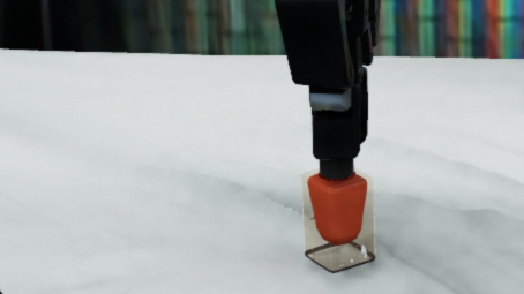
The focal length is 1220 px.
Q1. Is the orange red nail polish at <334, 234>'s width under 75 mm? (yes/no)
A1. Yes.

